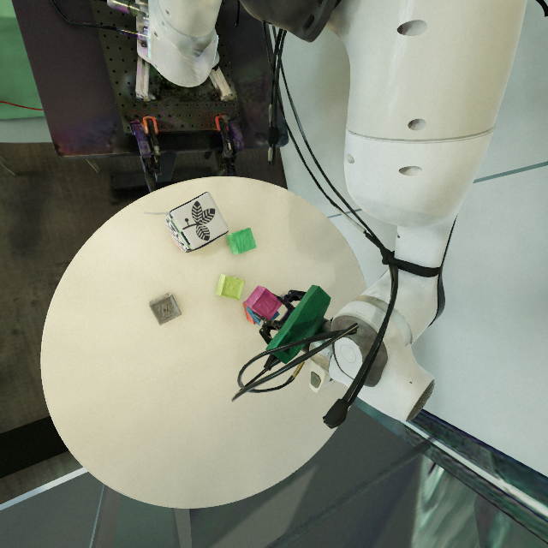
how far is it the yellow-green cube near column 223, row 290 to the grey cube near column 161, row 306 15.0 cm
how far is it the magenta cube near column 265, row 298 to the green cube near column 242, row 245 17.4 cm
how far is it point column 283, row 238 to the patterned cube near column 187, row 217 38.2 cm
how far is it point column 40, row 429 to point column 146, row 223 154.8 cm
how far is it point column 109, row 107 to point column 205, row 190 28.7 cm
